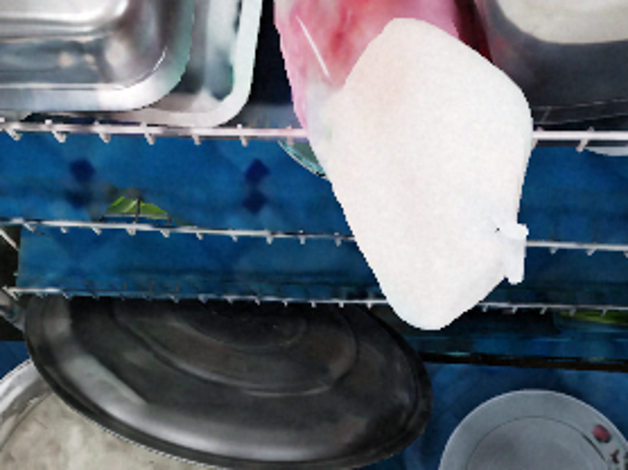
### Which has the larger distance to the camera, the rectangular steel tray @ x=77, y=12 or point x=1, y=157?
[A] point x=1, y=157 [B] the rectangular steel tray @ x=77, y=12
A

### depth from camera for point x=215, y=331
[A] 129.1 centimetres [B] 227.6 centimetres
A

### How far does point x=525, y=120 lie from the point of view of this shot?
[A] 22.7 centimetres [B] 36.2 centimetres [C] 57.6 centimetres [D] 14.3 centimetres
C

